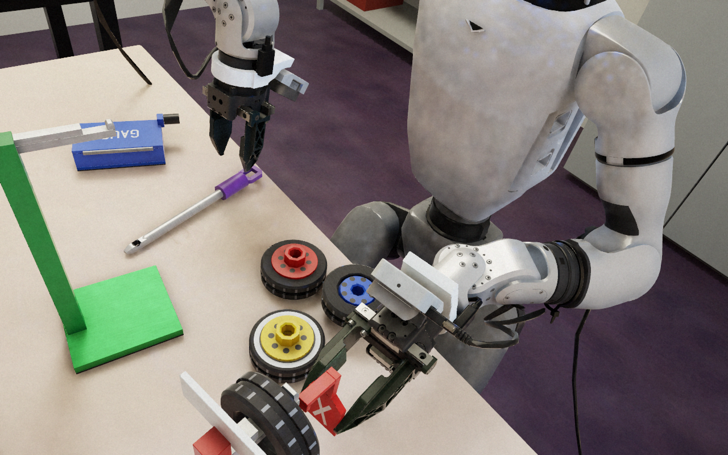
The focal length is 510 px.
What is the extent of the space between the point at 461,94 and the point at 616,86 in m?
0.16

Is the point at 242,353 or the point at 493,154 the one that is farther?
the point at 493,154

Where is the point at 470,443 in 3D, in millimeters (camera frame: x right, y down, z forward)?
(96, 195, 465)

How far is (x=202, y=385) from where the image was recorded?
46.8 cm

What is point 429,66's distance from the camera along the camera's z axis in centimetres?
58.2

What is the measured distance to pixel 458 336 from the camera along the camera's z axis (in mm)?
367

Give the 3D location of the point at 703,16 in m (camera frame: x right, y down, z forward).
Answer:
(1.050, -0.654, 1.593)

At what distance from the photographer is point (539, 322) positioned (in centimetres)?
160.6

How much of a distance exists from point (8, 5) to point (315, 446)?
1.14 metres

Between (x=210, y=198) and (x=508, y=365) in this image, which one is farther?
(x=508, y=365)

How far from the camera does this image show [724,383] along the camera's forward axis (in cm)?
154.1

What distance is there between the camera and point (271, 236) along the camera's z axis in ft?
2.01

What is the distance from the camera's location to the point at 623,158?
47.6 centimetres

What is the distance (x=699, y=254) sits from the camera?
6.116ft

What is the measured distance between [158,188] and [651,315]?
163.4 centimetres

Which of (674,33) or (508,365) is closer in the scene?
(508,365)

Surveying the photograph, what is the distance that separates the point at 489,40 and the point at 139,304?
17.10 inches
